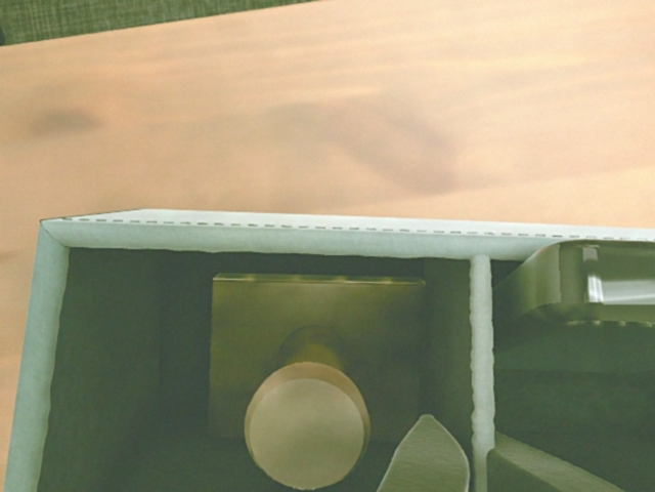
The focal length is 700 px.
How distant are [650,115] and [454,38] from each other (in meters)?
0.087

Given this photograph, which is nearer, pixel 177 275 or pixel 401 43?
pixel 177 275

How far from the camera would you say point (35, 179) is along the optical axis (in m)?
0.293

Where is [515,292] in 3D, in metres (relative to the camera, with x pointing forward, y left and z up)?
(0.139, -0.037, -0.009)

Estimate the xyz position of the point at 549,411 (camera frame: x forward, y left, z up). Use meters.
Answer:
(0.218, -0.069, -0.052)

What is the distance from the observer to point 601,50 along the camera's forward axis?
287mm

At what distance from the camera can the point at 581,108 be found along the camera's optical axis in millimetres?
289

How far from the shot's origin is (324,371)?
0.483 feet

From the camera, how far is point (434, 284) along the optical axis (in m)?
0.192

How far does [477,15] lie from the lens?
28.7cm

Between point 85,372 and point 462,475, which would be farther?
point 85,372

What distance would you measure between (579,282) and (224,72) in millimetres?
207

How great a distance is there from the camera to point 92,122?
0.291 meters

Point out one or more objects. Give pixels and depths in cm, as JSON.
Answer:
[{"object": "wooden stamp", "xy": [329, 371], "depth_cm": 14.8}]

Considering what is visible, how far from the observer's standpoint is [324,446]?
14.5cm

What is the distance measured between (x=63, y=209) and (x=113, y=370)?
0.467 ft

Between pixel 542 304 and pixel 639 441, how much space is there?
11.9cm

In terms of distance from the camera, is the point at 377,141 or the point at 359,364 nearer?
the point at 359,364
